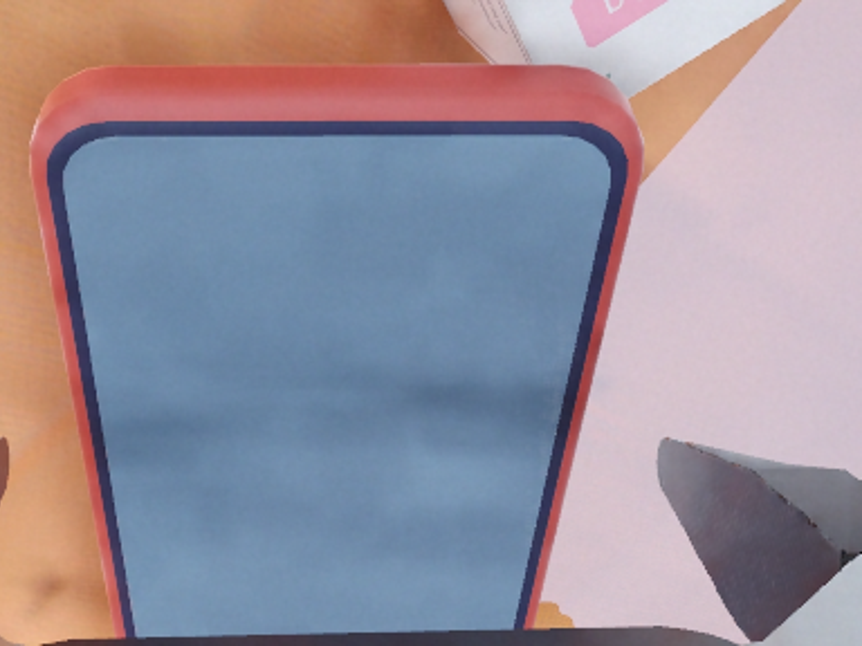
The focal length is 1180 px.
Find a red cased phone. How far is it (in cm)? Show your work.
Location: (306, 299)
Edge pixels: (63, 351), (601, 348)
Apparent size = sqrt((601 - 63)**2 + (351 - 348)**2) = 538 px
True size ~ 7.6 cm
Distance from the camera = focal length * true size / apparent size = 1180 * 7.6 / 538 = 16.7 cm
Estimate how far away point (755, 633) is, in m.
0.143
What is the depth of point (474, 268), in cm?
15.8
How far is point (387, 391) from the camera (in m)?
0.174
